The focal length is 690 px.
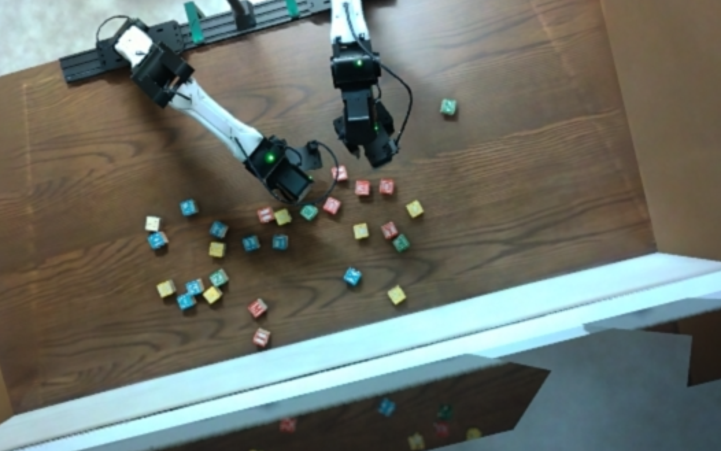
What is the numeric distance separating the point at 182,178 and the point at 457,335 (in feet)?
2.538

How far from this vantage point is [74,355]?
1.659 meters

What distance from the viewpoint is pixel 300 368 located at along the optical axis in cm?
134.4

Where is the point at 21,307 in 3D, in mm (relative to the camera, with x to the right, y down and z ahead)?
(-830, 201, 1659)

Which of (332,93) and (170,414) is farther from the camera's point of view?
(332,93)

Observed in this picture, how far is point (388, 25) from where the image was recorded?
5.316 feet

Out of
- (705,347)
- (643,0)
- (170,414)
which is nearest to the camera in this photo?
(705,347)

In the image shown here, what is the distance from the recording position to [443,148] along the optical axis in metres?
1.626

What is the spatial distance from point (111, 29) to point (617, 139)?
5.628 feet

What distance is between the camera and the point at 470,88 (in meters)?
1.620

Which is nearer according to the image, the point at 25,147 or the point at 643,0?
the point at 643,0

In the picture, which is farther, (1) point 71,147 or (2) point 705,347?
(1) point 71,147

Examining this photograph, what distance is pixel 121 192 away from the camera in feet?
5.398

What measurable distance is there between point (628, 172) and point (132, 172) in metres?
1.175

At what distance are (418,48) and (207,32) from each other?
497 mm

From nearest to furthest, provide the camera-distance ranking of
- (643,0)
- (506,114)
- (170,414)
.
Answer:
(170,414) → (643,0) → (506,114)

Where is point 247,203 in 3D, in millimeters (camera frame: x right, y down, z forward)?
(-271, -52, 1639)

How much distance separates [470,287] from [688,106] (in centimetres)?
60.7

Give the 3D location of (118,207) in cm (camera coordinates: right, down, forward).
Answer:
(-58.4, -4.3, 164.6)

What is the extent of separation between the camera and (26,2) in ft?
7.804

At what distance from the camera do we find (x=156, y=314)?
165.2 centimetres

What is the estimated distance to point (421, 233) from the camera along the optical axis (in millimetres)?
1632

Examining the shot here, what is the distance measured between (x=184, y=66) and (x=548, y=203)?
2.922ft
